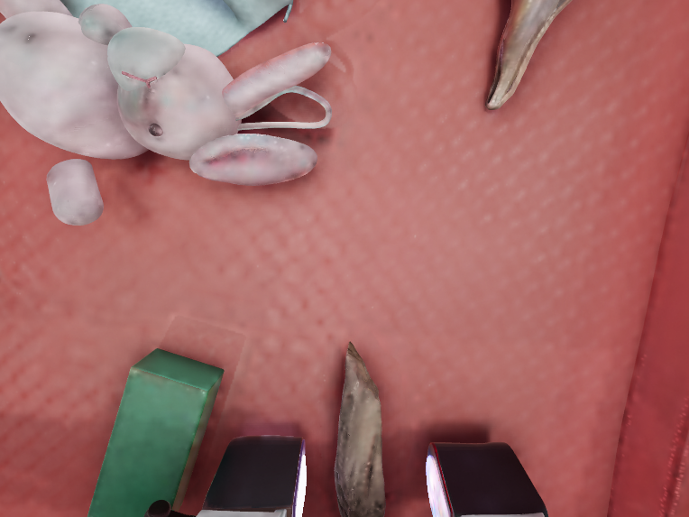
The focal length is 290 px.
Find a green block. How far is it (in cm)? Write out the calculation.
Pixel: (178, 413)
Edge pixels: (111, 430), (197, 457)
Span in the image = √((197 - 111)² + (457 - 430)²) = 90 px
Physical span ≈ 3.3 cm
Depth = focal length × physical span / span in the image = 290 × 3.3 / 90 = 10.6 cm
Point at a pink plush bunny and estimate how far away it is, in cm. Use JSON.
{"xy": [68, 67], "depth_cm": 7.5}
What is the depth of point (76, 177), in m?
0.084
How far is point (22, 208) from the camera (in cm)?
11.2
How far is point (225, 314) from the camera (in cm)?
11.6
